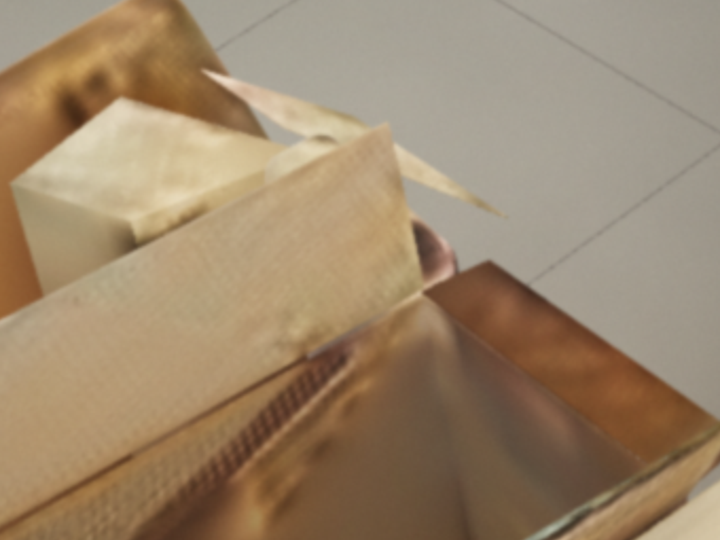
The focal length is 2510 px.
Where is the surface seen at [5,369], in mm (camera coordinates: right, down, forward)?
(-171, 48, 1212)

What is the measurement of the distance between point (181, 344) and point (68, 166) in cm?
23.8

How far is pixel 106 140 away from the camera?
147.7 cm

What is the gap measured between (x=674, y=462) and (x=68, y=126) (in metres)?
0.55

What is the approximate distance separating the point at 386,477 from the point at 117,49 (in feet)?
1.12

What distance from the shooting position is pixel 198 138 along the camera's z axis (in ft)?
4.81

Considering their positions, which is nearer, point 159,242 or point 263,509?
point 159,242

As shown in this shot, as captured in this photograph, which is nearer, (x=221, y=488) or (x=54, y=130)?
(x=221, y=488)

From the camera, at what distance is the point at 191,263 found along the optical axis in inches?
49.33

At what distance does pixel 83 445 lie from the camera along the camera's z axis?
1.25m

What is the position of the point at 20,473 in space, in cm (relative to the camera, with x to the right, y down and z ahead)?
(-16.7, 10.0, 123.7)

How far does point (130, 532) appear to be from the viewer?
1.29 m

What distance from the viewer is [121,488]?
4.165 ft

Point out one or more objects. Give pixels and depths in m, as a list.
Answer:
- carton (394, 430): 1.377 m

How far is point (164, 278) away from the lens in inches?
49.08

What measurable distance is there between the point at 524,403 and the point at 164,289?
19.8cm

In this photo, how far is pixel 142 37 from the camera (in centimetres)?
156.0

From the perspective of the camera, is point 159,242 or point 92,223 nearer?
point 159,242
